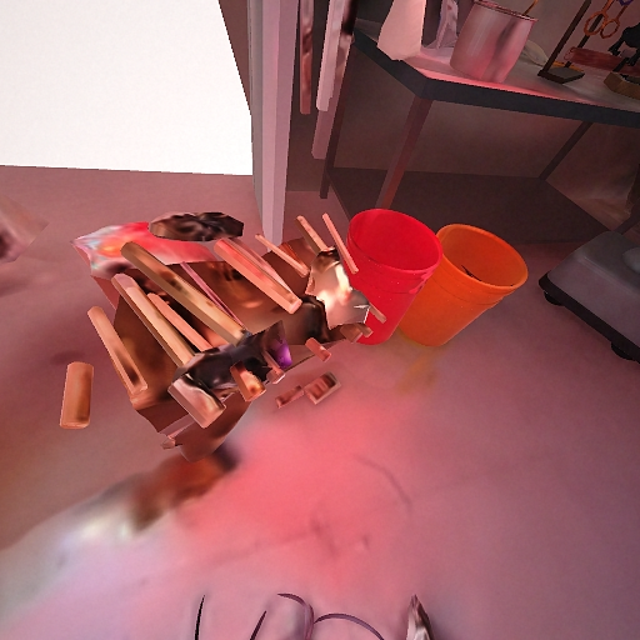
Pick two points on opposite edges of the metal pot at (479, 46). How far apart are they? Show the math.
Actual size ~ 16.1 cm
Edges: (465, 21), (523, 47)
Size in the image = sqrt((523 - 465)**2 + (47 - 21)**2) = 64 px
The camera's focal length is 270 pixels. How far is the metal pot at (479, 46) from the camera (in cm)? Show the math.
Depth = focal length * actual size / size in the image = 270 * 16.1 / 64 = 67.9 cm
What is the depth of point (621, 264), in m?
1.214
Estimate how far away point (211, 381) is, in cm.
50.8
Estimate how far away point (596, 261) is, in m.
1.193
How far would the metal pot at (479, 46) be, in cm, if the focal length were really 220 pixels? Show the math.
Depth = focal length * actual size / size in the image = 220 * 16.1 / 64 = 55.3 cm
